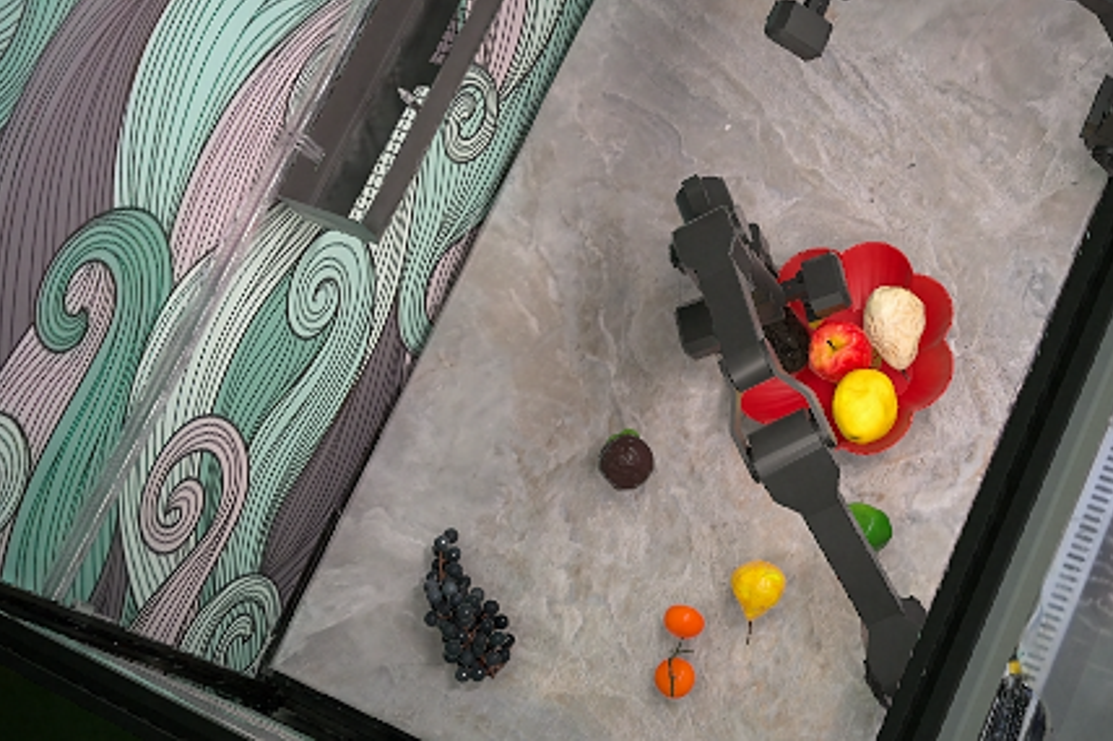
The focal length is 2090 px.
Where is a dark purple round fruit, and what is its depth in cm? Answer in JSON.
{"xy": [617, 466], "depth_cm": 229.5}
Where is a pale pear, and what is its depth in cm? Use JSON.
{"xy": [888, 310], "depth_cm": 223.3}
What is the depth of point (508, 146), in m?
2.609
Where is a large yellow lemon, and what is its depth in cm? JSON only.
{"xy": [875, 399], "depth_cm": 220.8}
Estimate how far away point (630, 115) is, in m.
2.537
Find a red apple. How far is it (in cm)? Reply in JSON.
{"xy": [836, 349], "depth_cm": 224.4}
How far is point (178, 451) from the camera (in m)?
2.231
